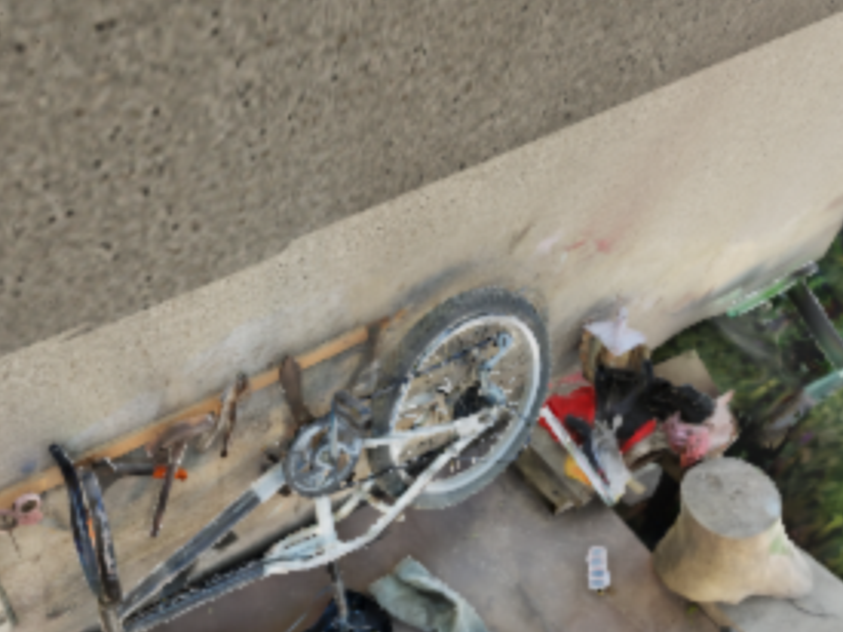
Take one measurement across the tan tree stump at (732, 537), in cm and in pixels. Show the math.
Real size ≈ 33.4 cm
Endpoints: (732, 457), (732, 604)
Size in the image = 604 - 457 = 147 px
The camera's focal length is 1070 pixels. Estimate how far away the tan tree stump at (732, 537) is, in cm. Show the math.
Distance from the camera = focal length × real size / size in the image = 1070 × 33.4 / 147 = 243.1 cm
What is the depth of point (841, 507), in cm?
303.2
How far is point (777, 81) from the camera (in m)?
2.44
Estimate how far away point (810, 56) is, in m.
2.46
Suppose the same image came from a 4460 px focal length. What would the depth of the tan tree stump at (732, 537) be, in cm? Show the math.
Distance from the camera = focal length × real size / size in the image = 4460 × 33.4 / 147 = 1013.4 cm
